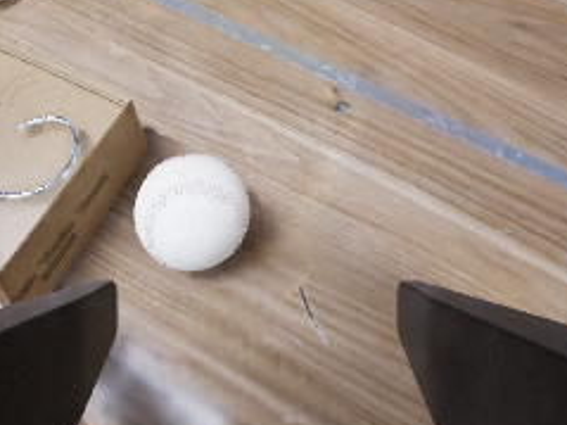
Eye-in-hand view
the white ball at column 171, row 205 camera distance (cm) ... 21.5
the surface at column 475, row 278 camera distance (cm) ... 30.7
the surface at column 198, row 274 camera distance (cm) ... 27.8
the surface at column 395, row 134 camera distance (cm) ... 33.6
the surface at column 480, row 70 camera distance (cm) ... 37.3
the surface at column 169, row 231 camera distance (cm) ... 21.7
